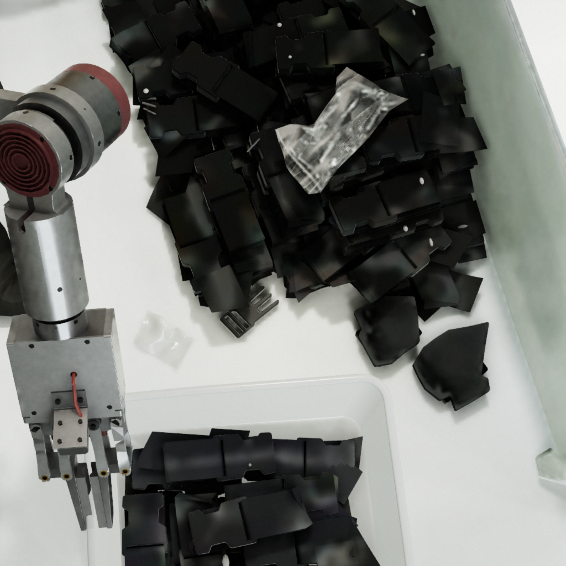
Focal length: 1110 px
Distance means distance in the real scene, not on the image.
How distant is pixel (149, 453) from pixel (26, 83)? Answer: 0.461m
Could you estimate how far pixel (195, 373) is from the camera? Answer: 1.192m
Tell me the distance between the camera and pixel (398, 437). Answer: 1.179m
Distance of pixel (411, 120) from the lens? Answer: 1.152m
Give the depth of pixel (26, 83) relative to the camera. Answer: 1.281m
